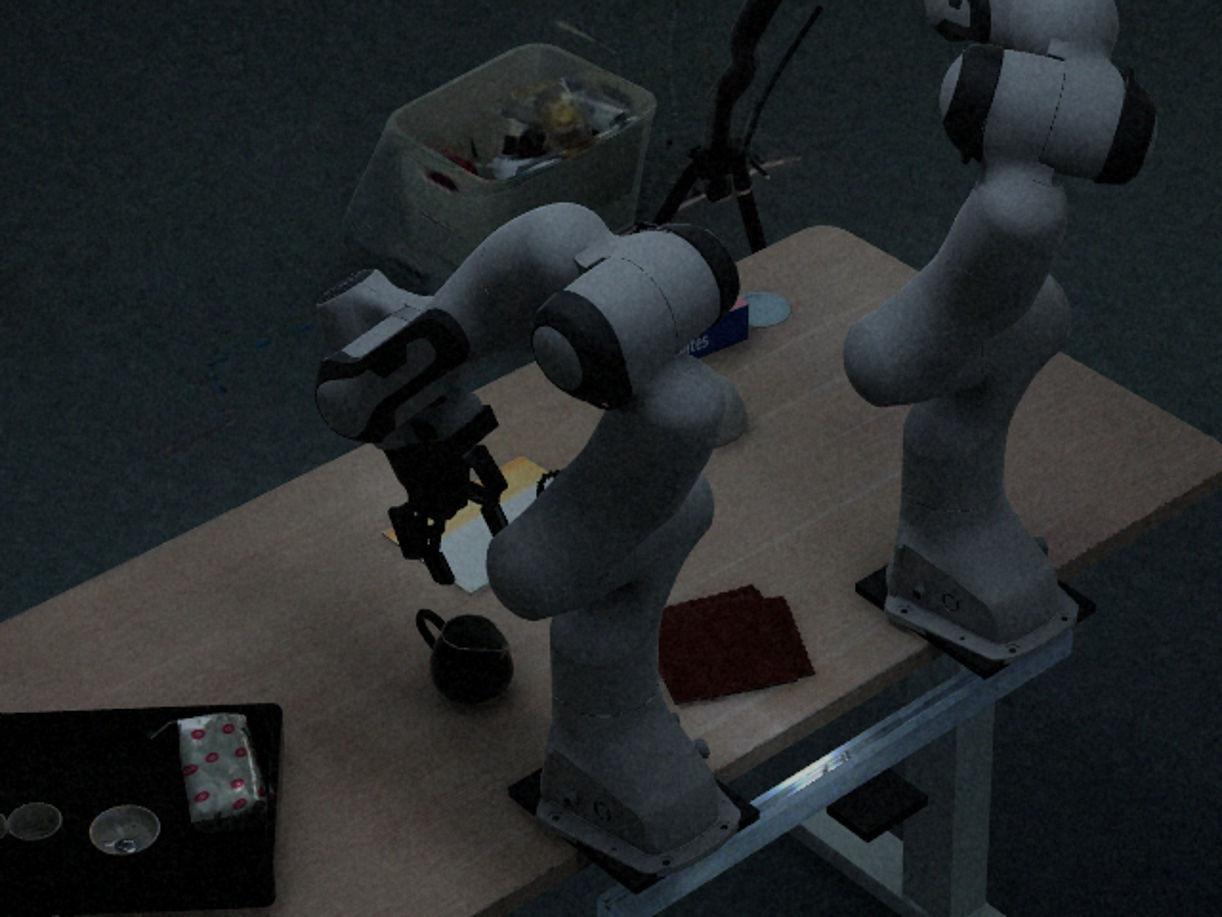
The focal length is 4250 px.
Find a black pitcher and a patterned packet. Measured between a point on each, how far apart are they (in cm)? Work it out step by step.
Black pitcher: pixel (476, 667), depth ≈ 453.7 cm
Patterned packet: pixel (212, 793), depth ≈ 439.4 cm
Gap across the image ≈ 29.5 cm
Depth gap = 453.7 - 439.4 = 14.3 cm
Straight-line distance = sqrt(gap across the image^2 + depth gap^2) = sqrt(29.5^2 + 14.3^2) = 32.8 cm
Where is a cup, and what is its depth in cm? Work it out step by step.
Location: (41, 833)
Opposite edges: (36, 802), (36, 869)
Apparent size = 869 - 802 = 67 px
Physical size ≈ 7.1 cm
Depth = focal length * physical size / apparent size = 4250 * 7.1 / 67 = 450.4 cm
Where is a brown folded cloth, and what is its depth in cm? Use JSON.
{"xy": [711, 631], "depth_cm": 464.9}
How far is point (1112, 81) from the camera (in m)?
4.25
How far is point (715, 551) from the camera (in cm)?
477.0
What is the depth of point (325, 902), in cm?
433.0
